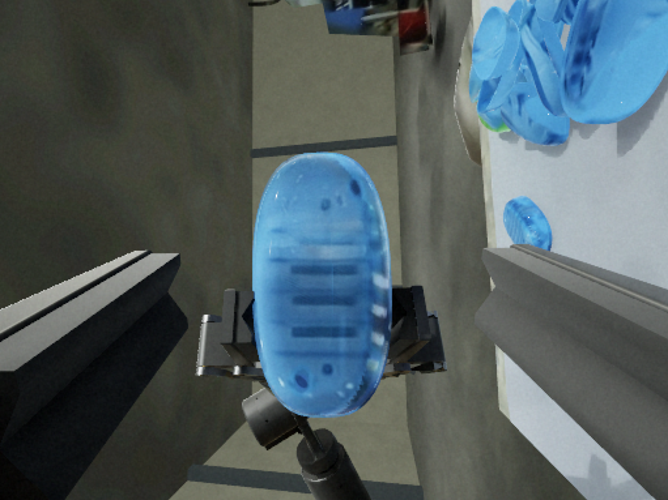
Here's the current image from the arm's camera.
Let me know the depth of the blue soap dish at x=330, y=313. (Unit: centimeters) About 13.3 cm
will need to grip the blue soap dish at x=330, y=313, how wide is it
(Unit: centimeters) About 5.7 cm
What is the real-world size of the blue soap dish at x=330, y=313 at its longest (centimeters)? About 10.3 cm
